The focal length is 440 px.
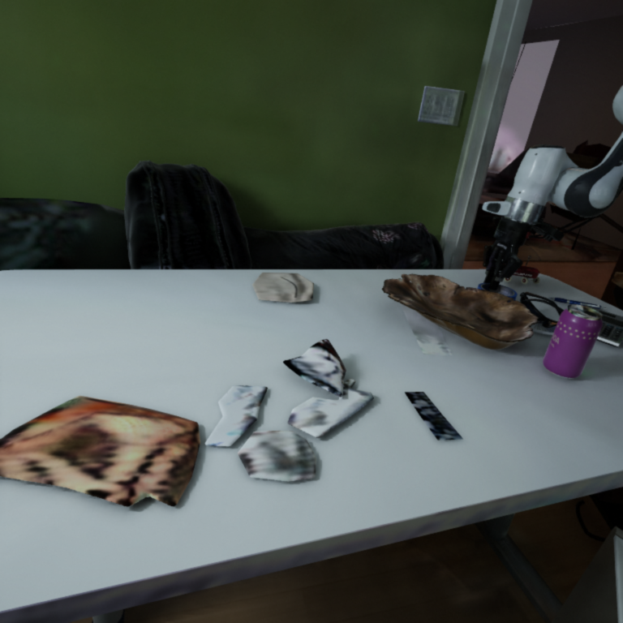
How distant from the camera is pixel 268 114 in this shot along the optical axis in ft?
4.960

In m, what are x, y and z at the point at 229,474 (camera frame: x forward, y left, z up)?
(0.496, 0.094, -0.185)

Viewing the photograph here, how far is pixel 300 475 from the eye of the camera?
1.633ft

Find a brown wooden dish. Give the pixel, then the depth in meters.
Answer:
(470, 305), 0.975 meters

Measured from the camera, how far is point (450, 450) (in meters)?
0.575

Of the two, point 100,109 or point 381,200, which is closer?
point 100,109

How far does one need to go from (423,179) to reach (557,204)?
0.810 metres

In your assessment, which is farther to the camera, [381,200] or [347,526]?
[381,200]

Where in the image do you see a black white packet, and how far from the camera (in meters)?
(327, 375), 0.665 meters

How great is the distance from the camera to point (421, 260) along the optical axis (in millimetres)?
1643

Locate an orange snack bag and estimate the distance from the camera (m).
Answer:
(116, 457), 0.478 m

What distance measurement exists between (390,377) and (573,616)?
1.830 ft

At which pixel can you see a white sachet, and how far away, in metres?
(236,420), 0.570 metres

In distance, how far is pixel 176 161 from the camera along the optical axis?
1.491 m

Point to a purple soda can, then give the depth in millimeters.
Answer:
[582,322], 736 millimeters

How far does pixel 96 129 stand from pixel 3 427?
1166 millimetres

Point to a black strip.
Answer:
(441, 423)

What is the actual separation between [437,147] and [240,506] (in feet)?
5.415

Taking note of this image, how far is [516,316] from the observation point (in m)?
0.910

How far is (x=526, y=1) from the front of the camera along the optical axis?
1.552m

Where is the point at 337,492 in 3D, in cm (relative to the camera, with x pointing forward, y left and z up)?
(49.0, -3.0, -20.4)

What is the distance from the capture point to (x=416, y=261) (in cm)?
164.1

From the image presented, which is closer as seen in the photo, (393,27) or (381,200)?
(393,27)
